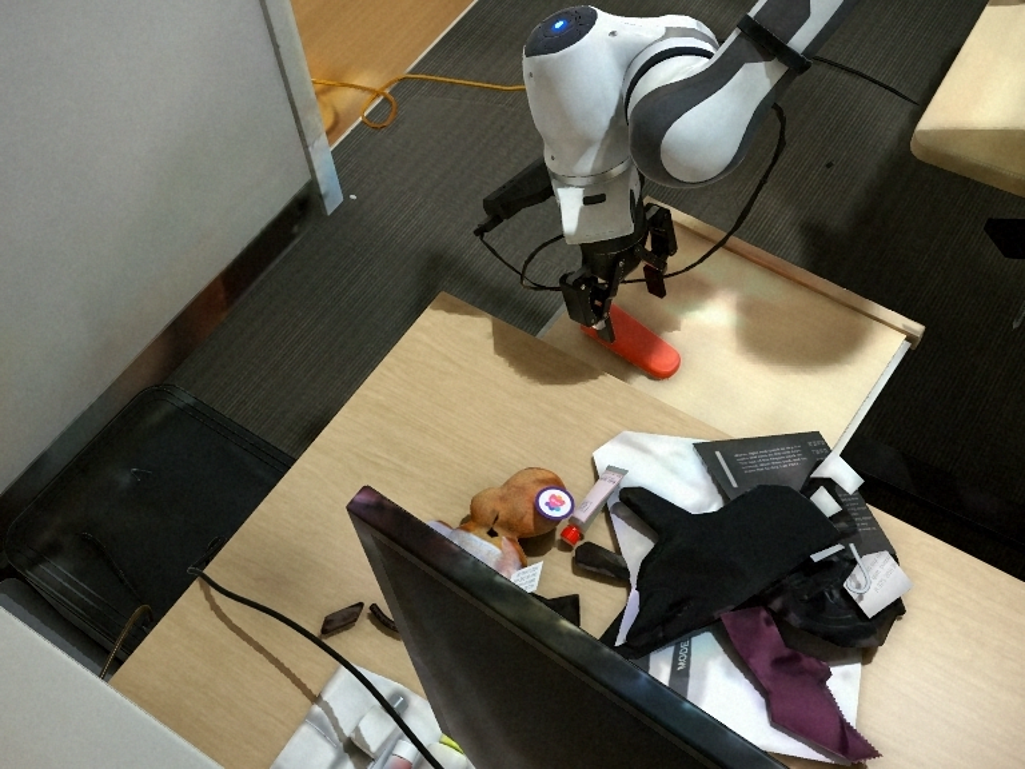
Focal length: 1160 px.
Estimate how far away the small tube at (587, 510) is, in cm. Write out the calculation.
True size: about 8.7 cm
Opposite edges: (566, 541), (618, 467)
Size in pixels = sqrt((618 - 566)^2 + (541 - 467)^2) = 90 px
Distance = focal length * true size / size in pixels = 1160 * 8.7 / 90 = 112.1 cm
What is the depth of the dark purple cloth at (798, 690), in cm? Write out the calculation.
True size: about 13.5 cm
Opposite edges: (748, 607), (837, 754)
Size in pixels = sqrt((837 - 748)^2 + (754 - 607)^2) = 172 px
Distance = focal length * true size / size in pixels = 1160 * 13.5 / 172 = 91.0 cm
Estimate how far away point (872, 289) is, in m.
2.160
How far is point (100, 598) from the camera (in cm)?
165.8
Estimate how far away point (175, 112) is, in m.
1.866
